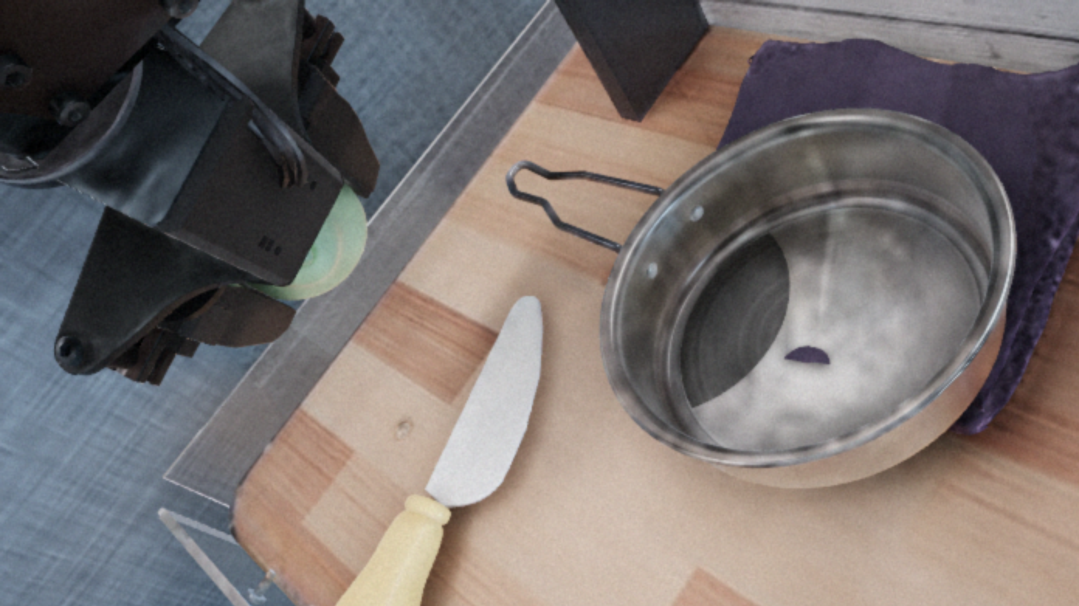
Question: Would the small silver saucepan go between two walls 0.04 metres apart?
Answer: No.

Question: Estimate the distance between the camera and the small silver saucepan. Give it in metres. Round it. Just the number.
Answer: 0.23

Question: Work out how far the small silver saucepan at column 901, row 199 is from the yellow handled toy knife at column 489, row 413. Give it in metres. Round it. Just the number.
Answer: 0.14

